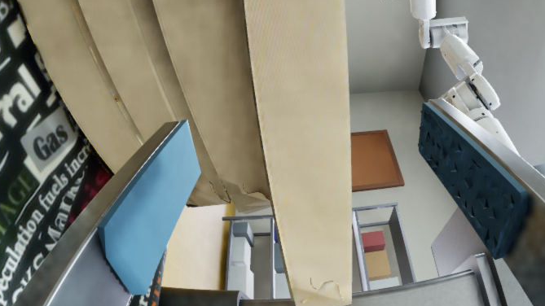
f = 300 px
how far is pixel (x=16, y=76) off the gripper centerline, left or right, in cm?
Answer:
Left 16.2 cm.
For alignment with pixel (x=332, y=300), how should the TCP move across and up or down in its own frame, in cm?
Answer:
Right 1.8 cm, down 14.5 cm.
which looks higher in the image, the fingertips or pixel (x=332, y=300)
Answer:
The fingertips.
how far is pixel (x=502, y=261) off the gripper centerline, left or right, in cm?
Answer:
Right 22.0 cm.
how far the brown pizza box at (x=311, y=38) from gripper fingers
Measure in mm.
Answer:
~44 mm.
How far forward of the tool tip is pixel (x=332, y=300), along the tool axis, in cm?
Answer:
~3.4 cm.
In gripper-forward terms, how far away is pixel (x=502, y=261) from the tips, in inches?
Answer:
~3.3 in.
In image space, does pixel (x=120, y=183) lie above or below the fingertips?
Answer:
Below.
